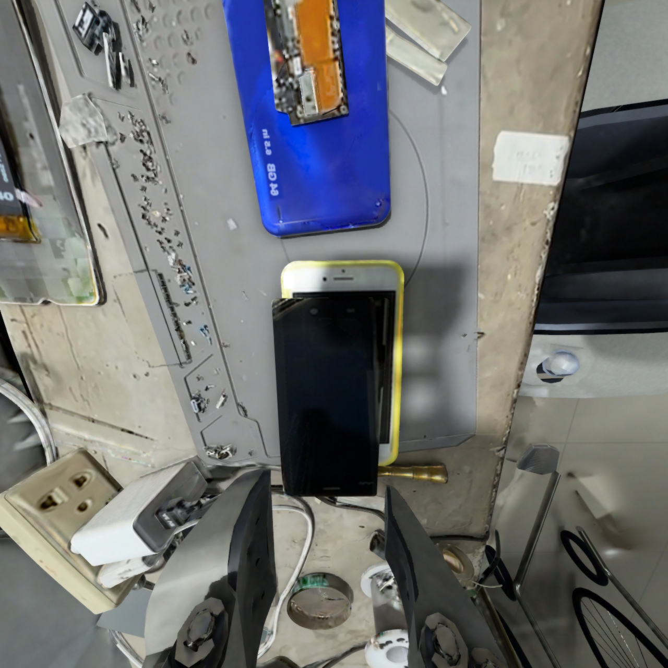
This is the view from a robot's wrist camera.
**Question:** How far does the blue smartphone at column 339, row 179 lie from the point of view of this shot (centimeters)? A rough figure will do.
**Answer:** 11 cm

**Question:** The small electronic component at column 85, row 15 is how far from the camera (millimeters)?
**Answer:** 99 mm

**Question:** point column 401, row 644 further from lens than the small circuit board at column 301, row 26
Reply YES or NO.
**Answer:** YES

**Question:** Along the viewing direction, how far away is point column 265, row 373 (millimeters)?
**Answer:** 148 mm

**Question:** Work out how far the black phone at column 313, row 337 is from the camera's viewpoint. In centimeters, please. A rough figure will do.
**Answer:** 12 cm

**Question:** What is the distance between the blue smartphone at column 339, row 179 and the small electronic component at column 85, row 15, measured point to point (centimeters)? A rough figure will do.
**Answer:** 15 cm

